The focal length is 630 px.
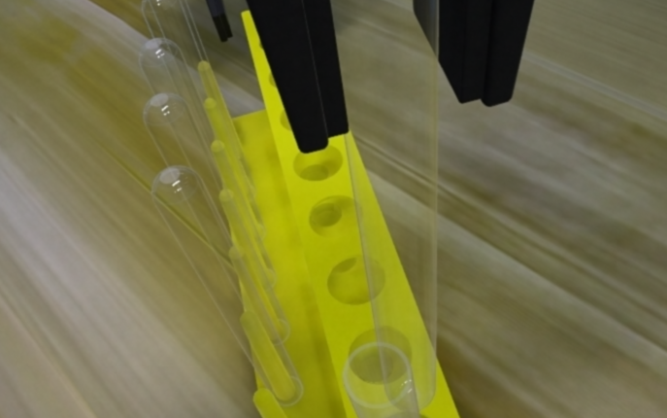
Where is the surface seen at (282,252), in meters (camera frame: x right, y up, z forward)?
(-0.028, -0.023, 0.337)

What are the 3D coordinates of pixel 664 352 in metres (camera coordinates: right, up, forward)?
(0.152, -0.066, 0.289)

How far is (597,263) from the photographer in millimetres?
323

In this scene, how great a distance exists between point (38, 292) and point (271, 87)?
0.614 feet

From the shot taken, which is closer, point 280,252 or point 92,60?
point 280,252

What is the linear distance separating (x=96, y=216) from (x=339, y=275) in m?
0.173

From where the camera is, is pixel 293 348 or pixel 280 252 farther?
pixel 280 252

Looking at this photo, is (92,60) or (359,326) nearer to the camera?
(359,326)

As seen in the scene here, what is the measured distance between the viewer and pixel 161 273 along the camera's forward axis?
1.178 ft

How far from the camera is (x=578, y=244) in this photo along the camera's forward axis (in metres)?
0.332

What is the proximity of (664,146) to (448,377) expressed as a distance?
0.192 m

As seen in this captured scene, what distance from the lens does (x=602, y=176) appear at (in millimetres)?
359

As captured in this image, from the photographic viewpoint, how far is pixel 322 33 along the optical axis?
72mm

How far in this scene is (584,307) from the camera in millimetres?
309

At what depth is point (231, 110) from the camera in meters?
0.442

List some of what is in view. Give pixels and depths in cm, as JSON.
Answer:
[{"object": "test tube", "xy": [395, 408], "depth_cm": 13.1}]

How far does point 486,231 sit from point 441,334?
6.8cm

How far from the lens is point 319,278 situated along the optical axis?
0.769 feet
